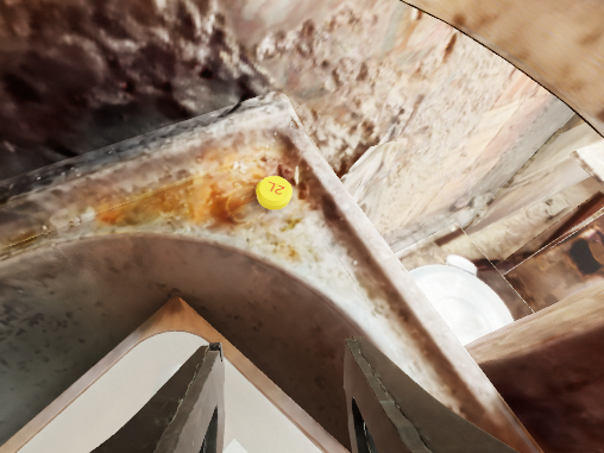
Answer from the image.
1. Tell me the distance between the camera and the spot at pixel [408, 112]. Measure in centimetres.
About 55.1 cm.
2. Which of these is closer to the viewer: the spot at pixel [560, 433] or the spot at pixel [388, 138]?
The spot at pixel [560, 433].
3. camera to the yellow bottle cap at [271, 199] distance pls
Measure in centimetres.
About 32.1 cm.
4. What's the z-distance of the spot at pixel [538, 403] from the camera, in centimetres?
About 29.9 cm.
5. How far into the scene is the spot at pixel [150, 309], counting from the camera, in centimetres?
About 37.6 cm.
